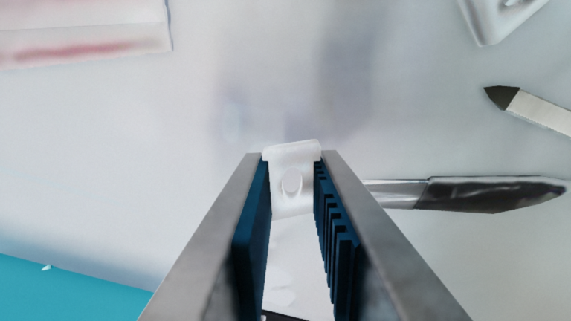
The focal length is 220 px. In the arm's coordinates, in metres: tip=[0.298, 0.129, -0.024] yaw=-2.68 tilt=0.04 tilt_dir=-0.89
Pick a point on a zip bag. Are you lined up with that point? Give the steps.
Zip bag: at (63, 43)
Going straight down, the gripper lands at: (290, 146)
Offset right in the image ≈ -0.118 m
Offset up in the image ≈ 0.060 m
Image right, in the arm's axes = (cos(yaw), sin(yaw)) = (cos(-2.68), sin(-2.68)) = (-0.895, -0.445)
Image up, in the arm's axes = (-sin(yaw), cos(yaw)) = (0.445, -0.895)
Move = offset right × image right + offset up × image up = -0.118 × (-0.895, -0.445) + 0.060 × (0.445, -0.895) = (0.132, -0.001) m
New position = tip + move = (0.298, 0.129) + (0.132, -0.001) = (0.430, 0.128) m
Length of the move = √(0.132² + (-0.001)²) = 0.132 m
Lined up (within 0.02 m)? 0.132 ≥ 0.02, so no
